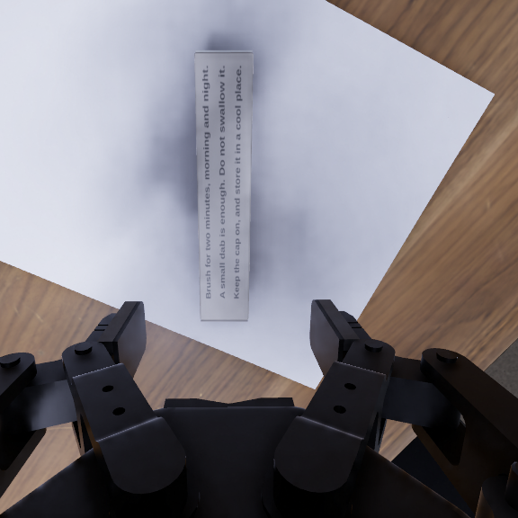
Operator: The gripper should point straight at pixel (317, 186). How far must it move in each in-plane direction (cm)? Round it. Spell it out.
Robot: six centimetres right / five centimetres up
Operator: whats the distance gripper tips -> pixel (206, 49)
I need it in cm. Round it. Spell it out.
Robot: fifteen centimetres
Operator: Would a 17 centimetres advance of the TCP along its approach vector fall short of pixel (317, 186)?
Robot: no
